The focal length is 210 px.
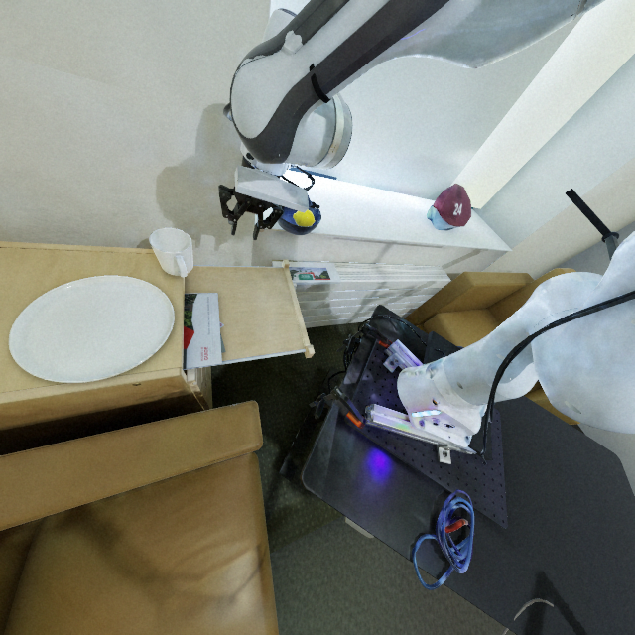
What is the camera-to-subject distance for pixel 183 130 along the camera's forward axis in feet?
1.62

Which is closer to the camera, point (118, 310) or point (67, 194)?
point (118, 310)

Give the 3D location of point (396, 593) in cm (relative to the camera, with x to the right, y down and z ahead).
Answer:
(35.2, 123.4, 94.0)

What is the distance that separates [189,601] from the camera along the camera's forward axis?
0.49 m

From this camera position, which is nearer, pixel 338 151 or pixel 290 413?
pixel 338 151

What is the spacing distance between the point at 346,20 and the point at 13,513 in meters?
0.77

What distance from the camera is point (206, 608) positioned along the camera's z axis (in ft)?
1.62

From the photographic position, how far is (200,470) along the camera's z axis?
63.2 cm

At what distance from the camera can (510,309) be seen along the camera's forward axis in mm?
1440

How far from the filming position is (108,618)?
17.58 inches

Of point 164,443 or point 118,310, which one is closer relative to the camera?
point 164,443

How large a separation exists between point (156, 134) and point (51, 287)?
1.398ft

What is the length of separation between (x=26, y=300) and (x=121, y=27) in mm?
554

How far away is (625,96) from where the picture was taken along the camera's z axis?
3.210ft

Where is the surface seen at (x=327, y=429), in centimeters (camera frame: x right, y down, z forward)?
(2.5, 26.8, 50.5)

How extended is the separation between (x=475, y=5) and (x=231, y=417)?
656 mm

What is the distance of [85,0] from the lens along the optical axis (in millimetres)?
336
